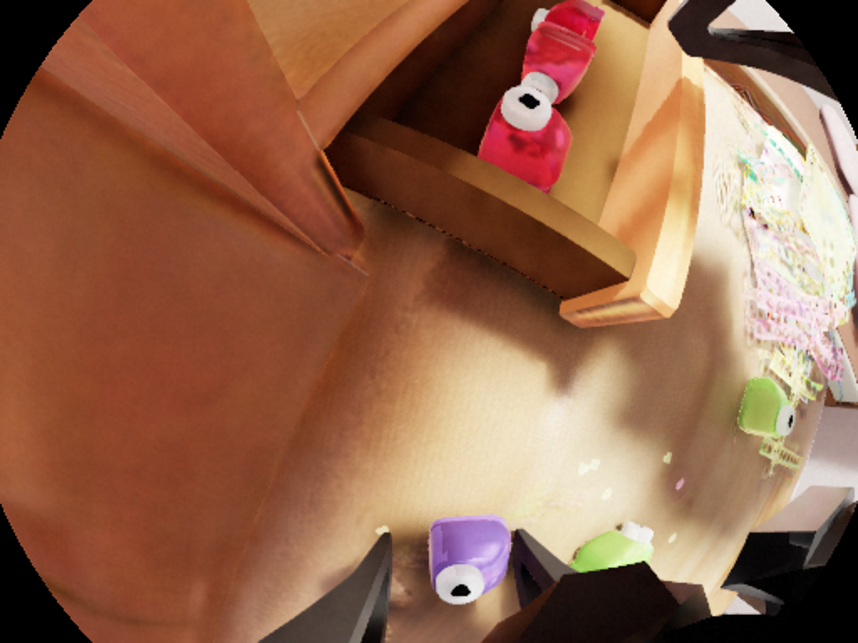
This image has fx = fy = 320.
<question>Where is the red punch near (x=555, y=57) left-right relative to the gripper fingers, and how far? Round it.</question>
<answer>Right: 4 cm.</answer>
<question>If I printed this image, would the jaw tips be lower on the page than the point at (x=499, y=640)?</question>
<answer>No.</answer>
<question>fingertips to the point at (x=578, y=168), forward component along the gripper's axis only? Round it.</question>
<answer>Approx. 3 cm.</answer>
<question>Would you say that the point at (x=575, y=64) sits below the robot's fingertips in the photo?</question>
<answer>No.</answer>
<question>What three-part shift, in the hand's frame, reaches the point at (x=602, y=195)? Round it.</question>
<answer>Right: 6 cm, up: 14 cm, forward: 3 cm.</answer>
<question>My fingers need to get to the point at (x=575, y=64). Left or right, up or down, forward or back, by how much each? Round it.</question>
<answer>Right: 5 cm, up: 19 cm, forward: 1 cm.</answer>
